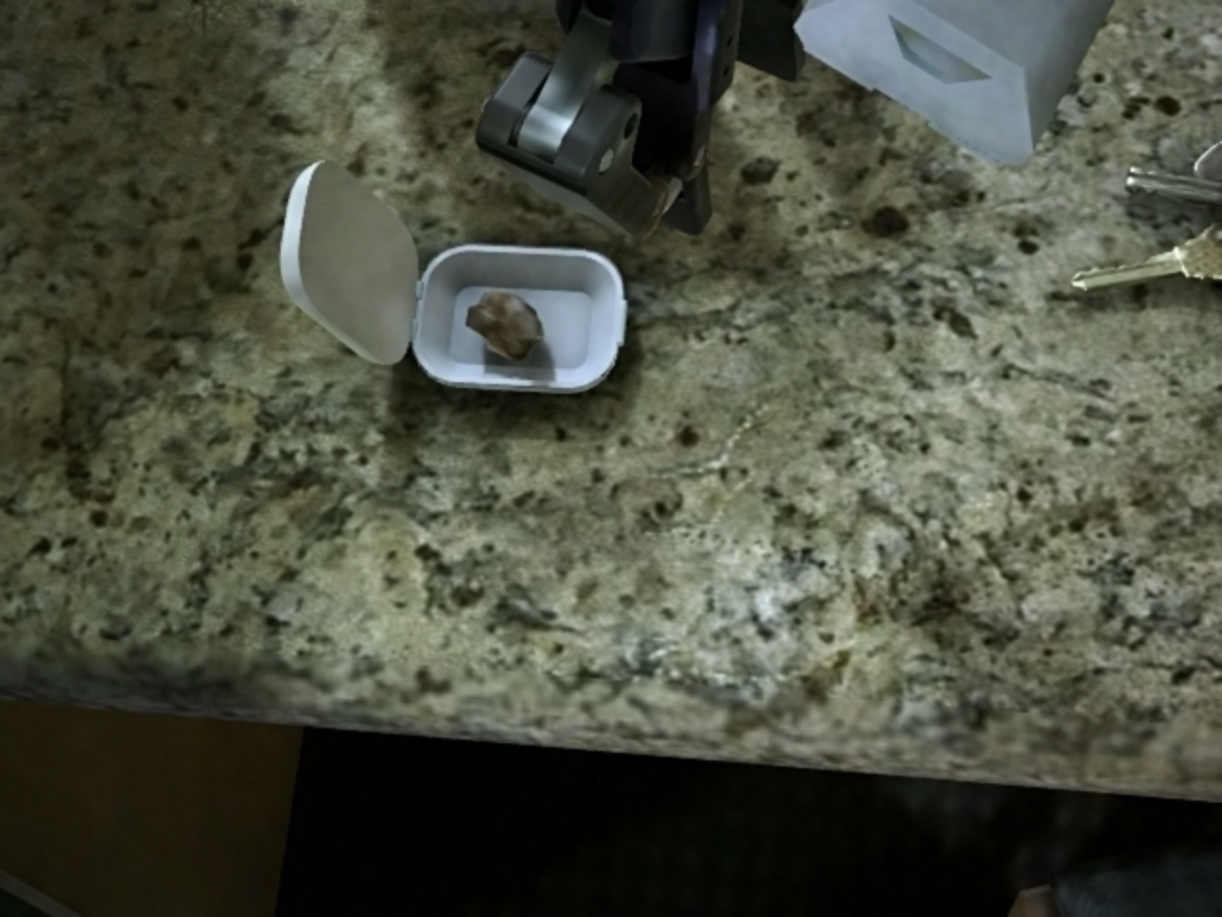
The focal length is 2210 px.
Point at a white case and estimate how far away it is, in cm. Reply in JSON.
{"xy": [377, 314], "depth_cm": 62.0}
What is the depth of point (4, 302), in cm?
66.4
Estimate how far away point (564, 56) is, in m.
0.447
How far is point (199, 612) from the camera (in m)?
0.622
